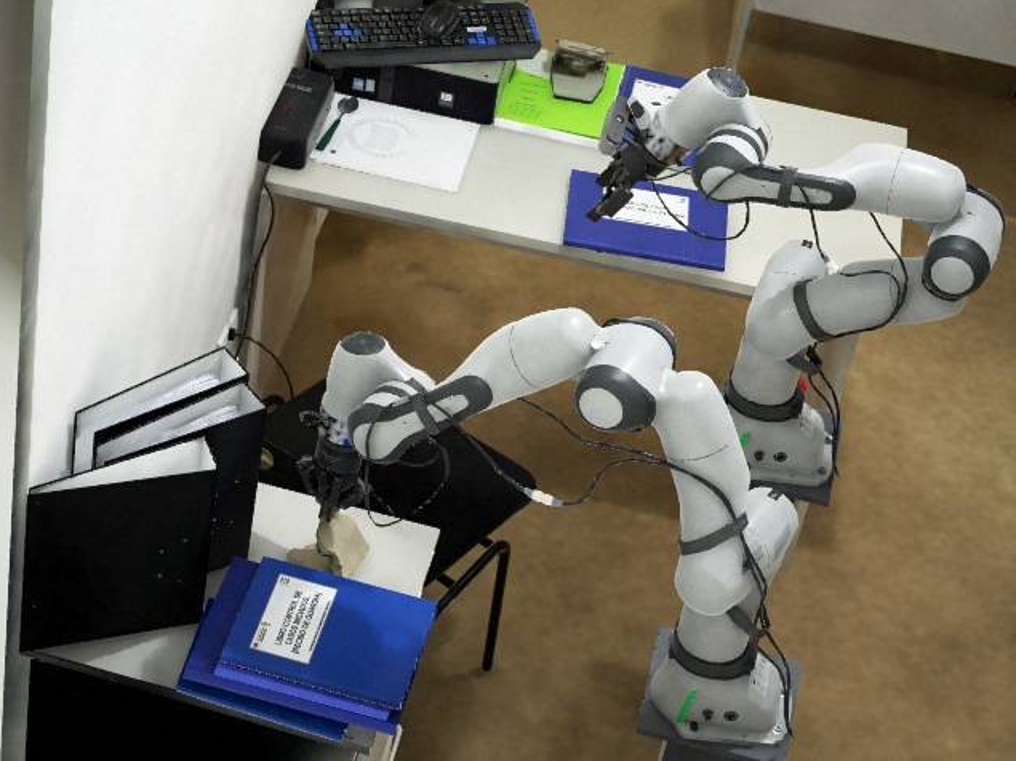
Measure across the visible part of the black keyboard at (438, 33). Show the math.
True size ≈ 45.6 cm
Endpoints: (307, 39), (535, 29)
Apparent size = √((535 − 307)² + (39 − 29)²) = 228 px
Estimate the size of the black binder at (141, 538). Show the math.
True size ≈ 29.5 cm
Endpoints: (24, 558), (212, 527)
Apparent size = √((212 − 24)² + (558 − 527)²) = 191 px
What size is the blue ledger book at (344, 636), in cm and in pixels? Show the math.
True size ≈ 28.6 cm
Endpoints: (241, 608), (418, 656)
Apparent size = √((418 − 241)² + (656 − 608)²) = 183 px
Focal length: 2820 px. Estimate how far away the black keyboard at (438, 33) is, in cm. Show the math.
Depth = focal length × true size / apparent size = 2820 × 45.6 / 228 = 564.0 cm
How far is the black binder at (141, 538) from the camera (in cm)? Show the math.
Depth = focal length × true size / apparent size = 2820 × 29.5 / 191 = 435.5 cm
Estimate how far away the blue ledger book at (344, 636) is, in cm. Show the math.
Depth = focal length × true size / apparent size = 2820 × 28.6 / 183 = 440.7 cm
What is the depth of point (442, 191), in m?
5.344
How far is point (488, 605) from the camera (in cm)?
558.6
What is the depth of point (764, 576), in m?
4.212
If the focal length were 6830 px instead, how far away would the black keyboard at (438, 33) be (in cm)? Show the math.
Depth = focal length × true size / apparent size = 6830 × 45.6 / 228 = 1366.0 cm
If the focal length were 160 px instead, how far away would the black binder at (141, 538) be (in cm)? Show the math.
Depth = focal length × true size / apparent size = 160 × 29.5 / 191 = 24.7 cm
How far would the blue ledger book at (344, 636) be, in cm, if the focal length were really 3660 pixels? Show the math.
Depth = focal length × true size / apparent size = 3660 × 28.6 / 183 = 572.0 cm
